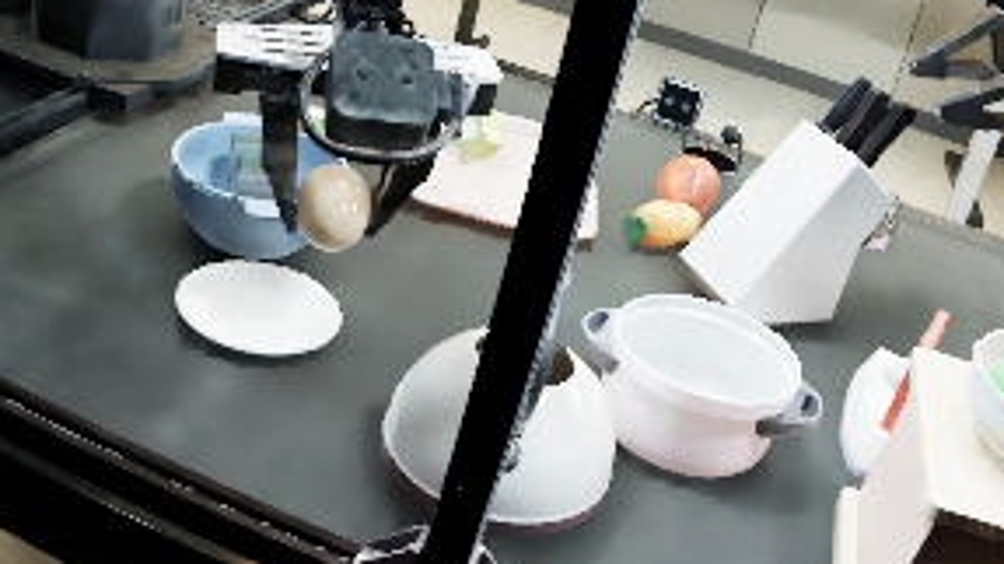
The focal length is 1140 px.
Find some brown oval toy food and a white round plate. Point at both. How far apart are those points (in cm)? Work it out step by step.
Brown oval toy food: pixel (323, 208), depth ≈ 61.5 cm
White round plate: pixel (239, 317), depth ≈ 66.6 cm
Difference across the image ≈ 8.6 cm
Depth difference = 66.6 - 61.5 = 5.1 cm
Distance = √(difference across the image² + depth difference²) = √(8.6² + 5.1²) = 10.0 cm
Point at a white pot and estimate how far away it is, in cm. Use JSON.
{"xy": [652, 362], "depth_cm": 68.7}
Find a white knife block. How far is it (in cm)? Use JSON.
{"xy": [795, 267], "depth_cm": 76.2}
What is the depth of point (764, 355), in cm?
65.1
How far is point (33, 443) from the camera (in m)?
0.520
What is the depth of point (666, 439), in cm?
59.1
